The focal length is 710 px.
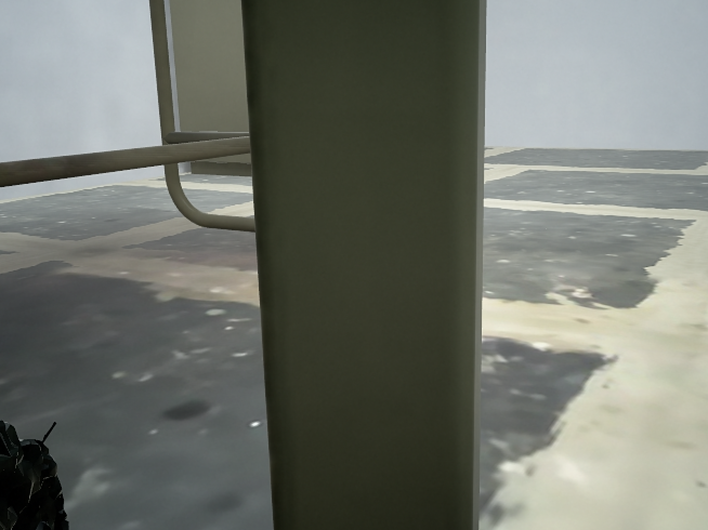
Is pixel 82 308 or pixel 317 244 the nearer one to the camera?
pixel 317 244

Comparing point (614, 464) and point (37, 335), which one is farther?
point (37, 335)

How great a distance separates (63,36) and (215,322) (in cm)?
137.5

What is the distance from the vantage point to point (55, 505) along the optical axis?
0.080m

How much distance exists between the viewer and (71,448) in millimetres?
479

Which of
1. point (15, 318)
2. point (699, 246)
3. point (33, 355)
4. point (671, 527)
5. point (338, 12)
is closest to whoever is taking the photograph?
point (338, 12)

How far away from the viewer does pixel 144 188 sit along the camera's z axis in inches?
72.60

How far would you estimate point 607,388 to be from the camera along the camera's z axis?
0.545 m

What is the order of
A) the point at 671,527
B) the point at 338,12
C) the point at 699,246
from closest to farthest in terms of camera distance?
the point at 338,12, the point at 671,527, the point at 699,246

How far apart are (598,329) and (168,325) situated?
42.8 cm

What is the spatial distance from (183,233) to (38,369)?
0.622 m

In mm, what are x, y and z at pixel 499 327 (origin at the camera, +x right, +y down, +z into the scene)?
(143, 61, 694)

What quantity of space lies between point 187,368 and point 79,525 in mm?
228

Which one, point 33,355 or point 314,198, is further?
point 33,355

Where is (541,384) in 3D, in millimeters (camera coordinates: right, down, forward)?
(148, 94, 557)

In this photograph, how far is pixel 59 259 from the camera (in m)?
1.052

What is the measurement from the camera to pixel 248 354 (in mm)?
642

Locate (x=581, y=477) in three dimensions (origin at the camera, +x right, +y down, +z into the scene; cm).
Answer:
(13.6, 12.7, 42.2)

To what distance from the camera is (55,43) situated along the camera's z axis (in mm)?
1786

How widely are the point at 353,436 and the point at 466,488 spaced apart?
10 mm

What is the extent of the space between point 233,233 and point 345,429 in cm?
117.4

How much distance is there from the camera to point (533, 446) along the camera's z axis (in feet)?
1.512

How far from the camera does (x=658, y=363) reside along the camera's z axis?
1.936ft
